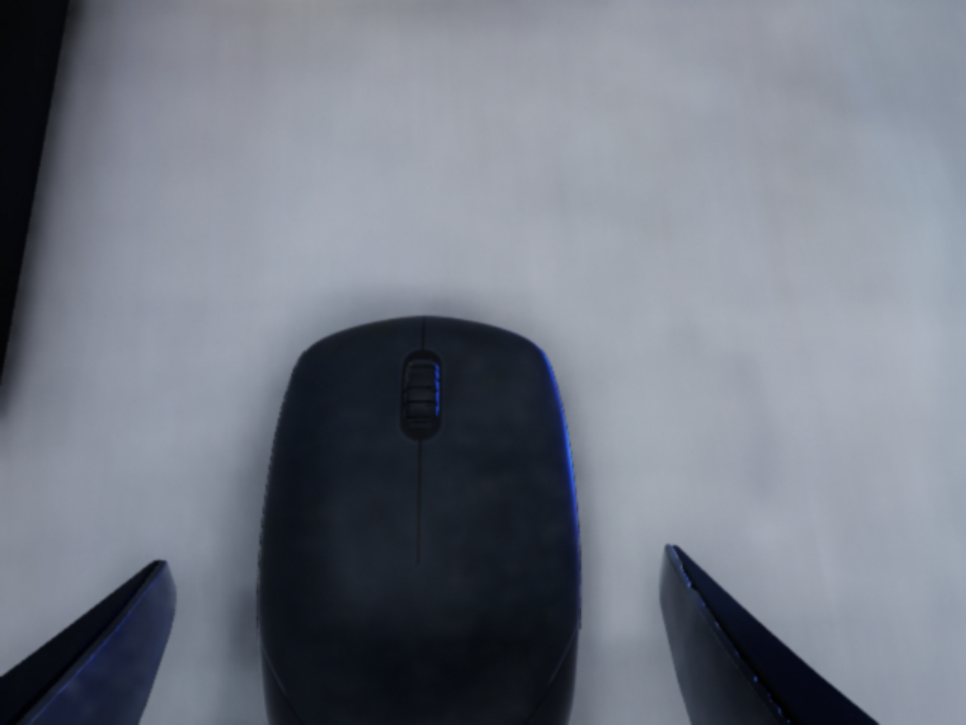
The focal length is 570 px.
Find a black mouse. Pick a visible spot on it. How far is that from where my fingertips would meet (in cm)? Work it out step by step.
Where the fingertips would meet: pixel (420, 577), depth ≈ 10.4 cm
Black mouse: pixel (427, 518), depth ≈ 10.0 cm
Ahead = object depth - fingertip depth = 10.0 - 10.4 = -0.4 cm
Right of the fingertips ≈ 0.2 cm
Down from the fingertips ≈ -1.2 cm
Distance = √(ahead² + right² + down²) = √((-0.4)² + 0.2² + (-1.2)²) = 1.3 cm
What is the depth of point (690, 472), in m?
0.137
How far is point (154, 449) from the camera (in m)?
0.132
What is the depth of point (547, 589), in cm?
10.1
